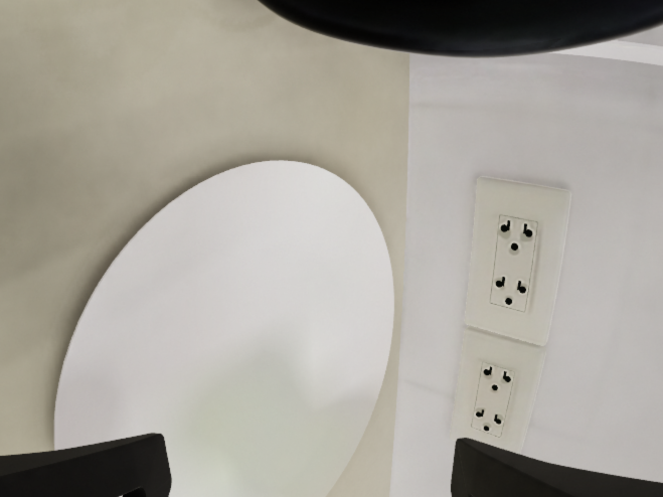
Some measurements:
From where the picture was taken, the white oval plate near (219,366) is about 24cm away.
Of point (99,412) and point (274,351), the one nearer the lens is point (99,412).
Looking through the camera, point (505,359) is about 35cm away.
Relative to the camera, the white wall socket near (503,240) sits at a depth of 33cm.
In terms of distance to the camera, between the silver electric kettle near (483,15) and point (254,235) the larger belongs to point (254,235).
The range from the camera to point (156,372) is 21cm.
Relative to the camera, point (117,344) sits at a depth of 19cm.
